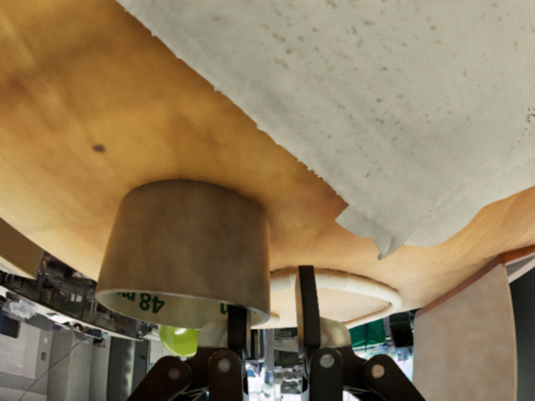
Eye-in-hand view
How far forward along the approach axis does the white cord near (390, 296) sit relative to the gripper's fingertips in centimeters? It's 4.7 centimeters.
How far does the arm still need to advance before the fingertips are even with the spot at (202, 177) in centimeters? 2.2 centimeters along the approach axis.
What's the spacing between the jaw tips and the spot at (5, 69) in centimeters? Roughly 14.4 centimeters.
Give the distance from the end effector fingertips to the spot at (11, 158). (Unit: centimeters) 14.7 centimeters from the fingertips.
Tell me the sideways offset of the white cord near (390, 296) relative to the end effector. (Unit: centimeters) Should be 12.7 centimeters to the right.
